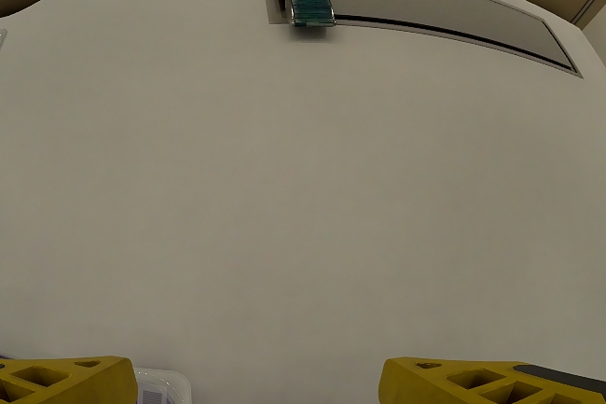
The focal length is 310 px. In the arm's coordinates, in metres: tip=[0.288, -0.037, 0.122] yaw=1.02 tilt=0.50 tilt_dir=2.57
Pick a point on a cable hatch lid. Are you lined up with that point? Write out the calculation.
Cable hatch lid: at (350, 0)
Going straight down, the gripper lands at: (257, 343)
Gap right in the picture ≈ 0.094 m
Gap up in the picture ≈ 0.311 m
Picture right, in the arm's axes = (cos(yaw), sin(yaw)) = (cos(1.02), sin(1.02)) = (0.523, 0.852)
Picture up, in the arm's axes = (-sin(yaw), cos(yaw)) = (-0.852, 0.523)
Move = gap right · picture right + gap up · picture up = 0.094 · (0.523, 0.852) + 0.311 · (-0.852, 0.523) = (-0.216, 0.243) m
Goal = tip + move = (0.288, -0.037) + (-0.216, 0.243) = (0.072, 0.206) m
Distance to move = √((-0.216)² + 0.243²) = 0.325 m
Lined up (within 0.02 m)? 0.325 ≥ 0.02, so no
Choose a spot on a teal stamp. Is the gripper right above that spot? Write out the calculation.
Teal stamp: at (320, 10)
Going straight down, the gripper lands at: (257, 343)
Gap right in the picture ≈ 0.051 m
Gap up in the picture ≈ 0.251 m
Picture right, in the arm's axes = (cos(yaw), sin(yaw)) = (cos(1.02), sin(1.02)) = (0.523, 0.852)
Picture up, in the arm's axes = (-sin(yaw), cos(yaw)) = (-0.852, 0.523)
Move = gap right · picture right + gap up · picture up = 0.051 · (0.523, 0.852) + 0.251 · (-0.852, 0.523) = (-0.187, 0.175) m
Goal = tip + move = (0.288, -0.037) + (-0.187, 0.175) = (0.101, 0.138) m
Distance to move = √((-0.187)² + 0.175²) = 0.256 m
Lined up (within 0.02 m)? 0.256 ≥ 0.02, so no
